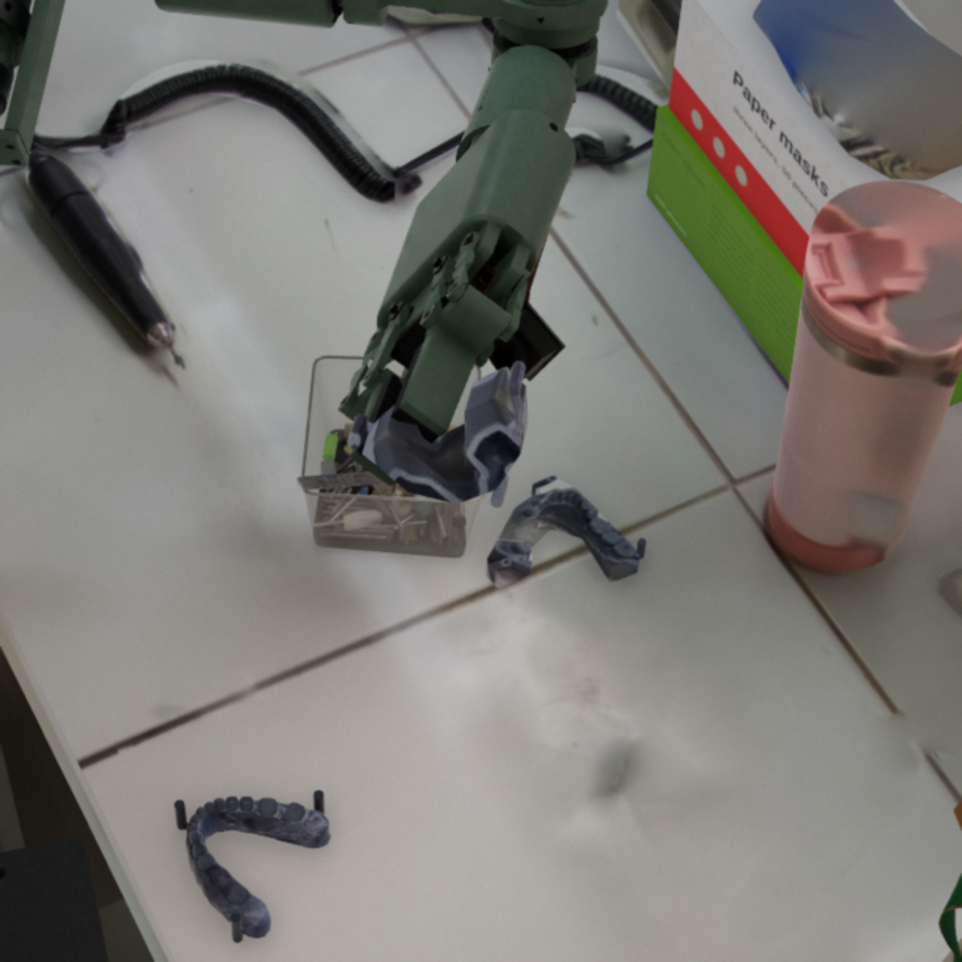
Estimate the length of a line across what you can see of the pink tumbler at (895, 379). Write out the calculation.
Actual size ≈ 8.4 cm
Endpoints: (791, 364), (954, 388)
Apparent size = √((954 - 791)² + (388 - 364)²) = 165 px
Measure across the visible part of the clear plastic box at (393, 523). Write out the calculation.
Actual size ≈ 8.9 cm
Endpoints: (309, 521), (473, 526)
Apparent size = √((473 - 309)² + (526 - 521)²) = 164 px
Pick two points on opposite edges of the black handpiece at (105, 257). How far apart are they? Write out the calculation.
Actual size ≈ 2.8 cm
Endpoints: (86, 271), (125, 244)
Apparent size = √((125 - 86)² + (271 - 244)²) = 47 px
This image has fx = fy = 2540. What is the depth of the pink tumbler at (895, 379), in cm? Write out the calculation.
Depth = focal length · actual size / apparent size = 2540 · 8.4 / 165 = 129.3 cm
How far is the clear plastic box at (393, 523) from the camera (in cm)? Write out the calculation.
Depth = focal length · actual size / apparent size = 2540 · 8.9 / 164 = 137.8 cm
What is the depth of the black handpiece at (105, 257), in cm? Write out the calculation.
Depth = focal length · actual size / apparent size = 2540 · 2.8 / 47 = 151.3 cm
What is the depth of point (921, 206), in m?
1.245
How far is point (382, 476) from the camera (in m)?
1.091
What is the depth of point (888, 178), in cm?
134.4
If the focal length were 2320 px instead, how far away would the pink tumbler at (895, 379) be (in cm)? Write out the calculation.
Depth = focal length · actual size / apparent size = 2320 · 8.4 / 165 = 118.1 cm
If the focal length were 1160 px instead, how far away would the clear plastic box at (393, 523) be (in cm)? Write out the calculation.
Depth = focal length · actual size / apparent size = 1160 · 8.9 / 164 = 63.0 cm
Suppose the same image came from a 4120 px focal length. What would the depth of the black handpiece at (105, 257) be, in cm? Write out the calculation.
Depth = focal length · actual size / apparent size = 4120 · 2.8 / 47 = 245.4 cm
